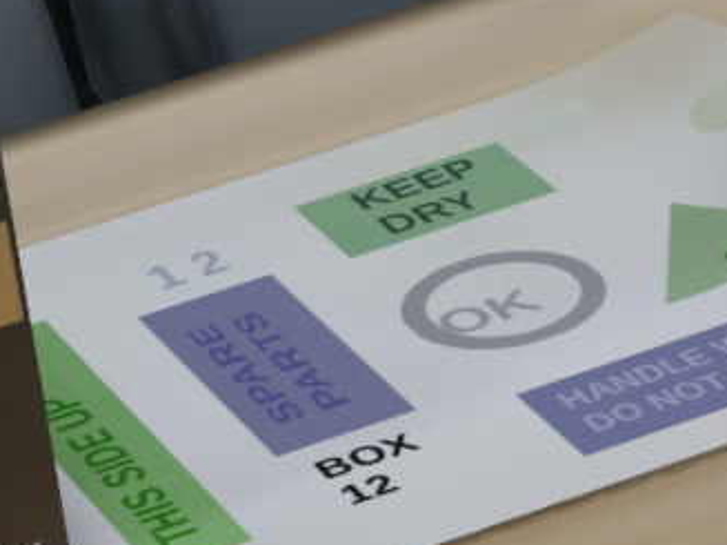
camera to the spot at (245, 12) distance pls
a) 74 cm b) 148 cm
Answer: b
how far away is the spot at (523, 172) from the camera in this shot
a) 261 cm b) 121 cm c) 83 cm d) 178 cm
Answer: c
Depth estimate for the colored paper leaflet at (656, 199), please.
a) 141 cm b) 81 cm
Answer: b
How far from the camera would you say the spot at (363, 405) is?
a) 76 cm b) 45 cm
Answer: a
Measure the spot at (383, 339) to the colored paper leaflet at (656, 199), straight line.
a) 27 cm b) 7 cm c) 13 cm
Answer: b
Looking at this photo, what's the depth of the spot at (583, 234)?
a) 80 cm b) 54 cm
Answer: a
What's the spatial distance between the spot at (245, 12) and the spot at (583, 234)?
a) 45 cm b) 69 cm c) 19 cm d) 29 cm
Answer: b
